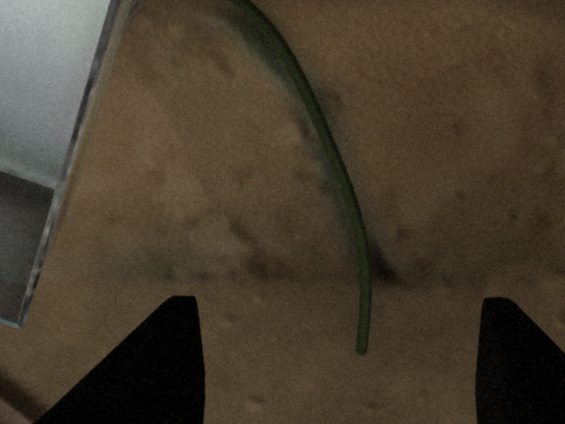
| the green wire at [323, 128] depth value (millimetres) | 321 |
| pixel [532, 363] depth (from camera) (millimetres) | 93 |
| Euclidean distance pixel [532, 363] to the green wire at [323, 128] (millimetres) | 232 |
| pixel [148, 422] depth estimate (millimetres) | 90 |
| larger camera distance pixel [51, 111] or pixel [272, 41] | pixel [272, 41] |
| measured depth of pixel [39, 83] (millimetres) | 244 |
